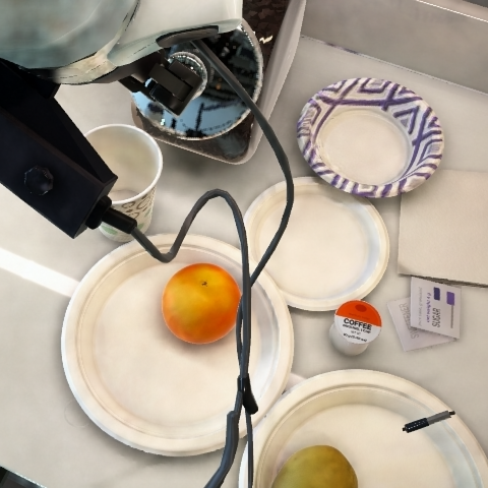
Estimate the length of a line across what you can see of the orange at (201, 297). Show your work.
Real size ≈ 7.6 cm
Edge pixels: (201, 263), (201, 343)
Apparent size = 343 - 263 = 80 px
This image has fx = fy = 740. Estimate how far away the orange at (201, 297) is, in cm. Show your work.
Distance = focal length * real size / apparent size = 740 * 7.6 / 80 = 70.3 cm
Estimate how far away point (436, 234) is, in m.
0.76
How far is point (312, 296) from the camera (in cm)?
74.4
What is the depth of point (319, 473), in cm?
61.7
